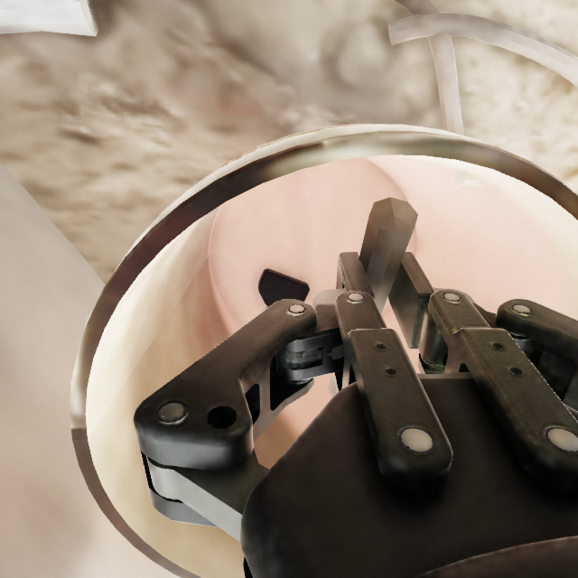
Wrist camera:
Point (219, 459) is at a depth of 7.8 cm.
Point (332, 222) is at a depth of 31.9 cm.
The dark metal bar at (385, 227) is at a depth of 13.2 cm.
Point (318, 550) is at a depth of 6.1 cm.
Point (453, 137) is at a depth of 11.5 cm.
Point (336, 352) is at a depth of 12.2 cm.
